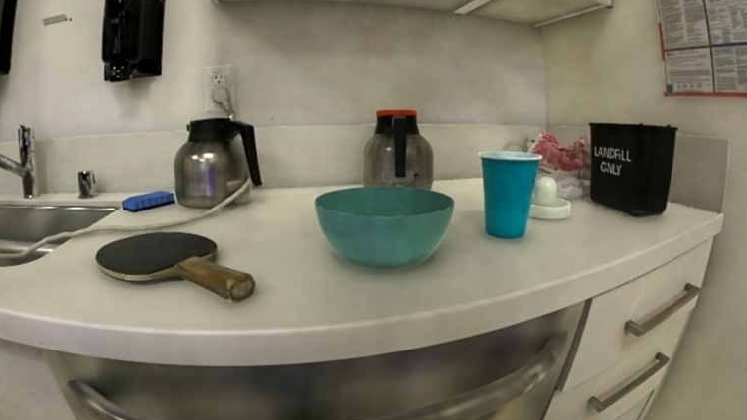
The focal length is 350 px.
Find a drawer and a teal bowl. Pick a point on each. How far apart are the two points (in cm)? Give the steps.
Drawer: at (608, 331), depth: about 33.7 cm
Teal bowl: at (349, 218), depth: about 35.6 cm
Gap across the image: about 40.1 cm
Depth gap = 35.6 - 33.7 = 1.9 cm
Distance = sqrt(gap across the image^2 + depth gap^2) = sqrt(40.1^2 + 1.9^2) = 40.1 cm
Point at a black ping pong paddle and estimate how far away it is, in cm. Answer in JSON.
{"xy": [154, 248], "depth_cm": 40.2}
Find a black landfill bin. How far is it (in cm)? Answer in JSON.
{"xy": [619, 157], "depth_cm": 49.2}
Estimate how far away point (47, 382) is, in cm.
26.1
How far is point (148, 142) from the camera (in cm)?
80.8
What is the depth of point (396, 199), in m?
0.501
